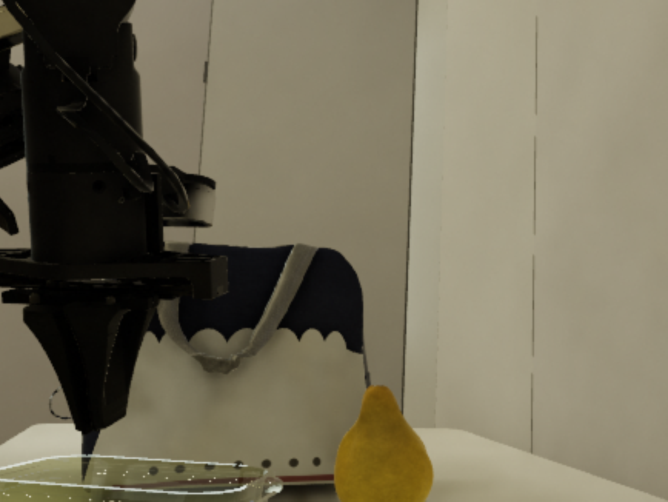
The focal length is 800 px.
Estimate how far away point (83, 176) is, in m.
0.38
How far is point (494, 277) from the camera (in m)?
1.17
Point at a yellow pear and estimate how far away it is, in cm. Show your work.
Location: (368, 456)
Endpoints: (340, 443), (422, 443)
Apparent span = 422 - 340 = 82 px
True span ≈ 6.1 cm
Distance = focal length × true span / apparent span = 800 × 6.1 / 82 = 59.5 cm
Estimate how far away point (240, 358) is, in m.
0.59
